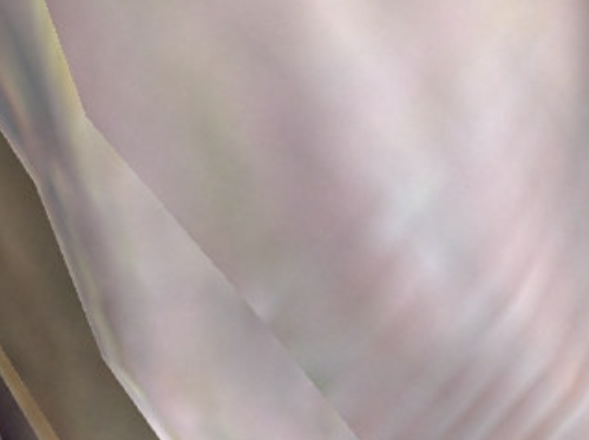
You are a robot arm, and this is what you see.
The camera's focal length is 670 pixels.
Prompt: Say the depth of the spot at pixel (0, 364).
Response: Around 4.8 centimetres

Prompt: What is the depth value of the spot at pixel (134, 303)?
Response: Around 3.3 centimetres

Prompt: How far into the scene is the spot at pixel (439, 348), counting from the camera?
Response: Around 3.0 centimetres

